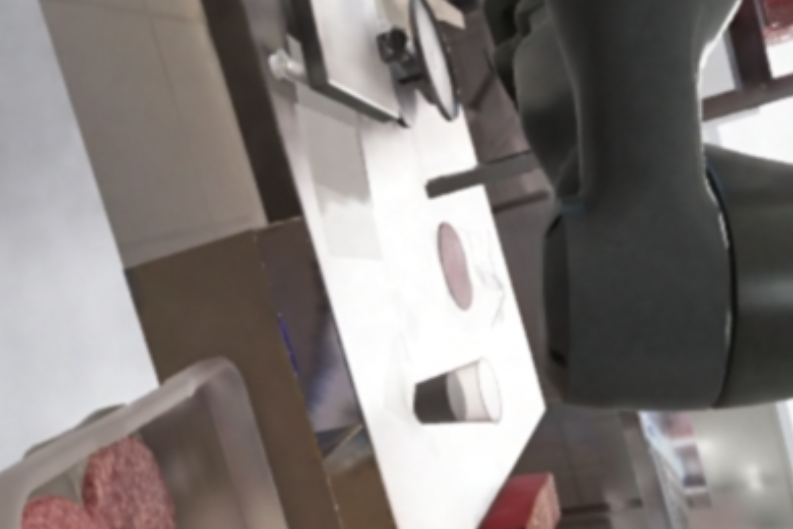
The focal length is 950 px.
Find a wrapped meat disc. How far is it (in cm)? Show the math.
Pixel: (470, 263)
Edge pixels: (454, 227), (482, 333)
Size in pixels = √((482 − 454)² + (333 − 227)²) = 110 px
Physical size ≈ 14.4 cm
Distance = focal length × physical size ÷ size in pixels = 950 × 14.4 ÷ 110 = 124.4 cm
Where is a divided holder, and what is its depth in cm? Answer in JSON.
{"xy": [318, 501], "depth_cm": 81.2}
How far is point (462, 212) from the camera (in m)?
1.382
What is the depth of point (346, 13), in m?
1.015
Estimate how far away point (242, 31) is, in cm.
86.6
